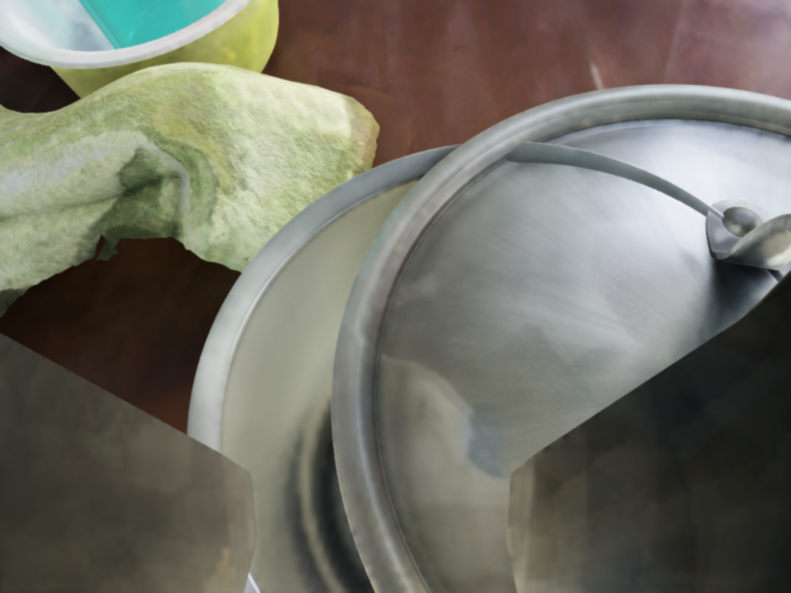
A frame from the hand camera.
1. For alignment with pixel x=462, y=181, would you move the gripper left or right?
Right
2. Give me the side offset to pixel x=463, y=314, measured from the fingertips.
Right: 1.9 cm
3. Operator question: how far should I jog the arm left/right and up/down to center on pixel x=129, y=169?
Left: 8.8 cm, then up: 1.4 cm
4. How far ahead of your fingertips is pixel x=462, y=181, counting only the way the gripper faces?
Roughly 11.5 cm
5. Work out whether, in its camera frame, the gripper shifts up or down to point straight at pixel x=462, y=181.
Up
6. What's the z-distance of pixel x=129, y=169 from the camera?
Roughly 24.8 cm
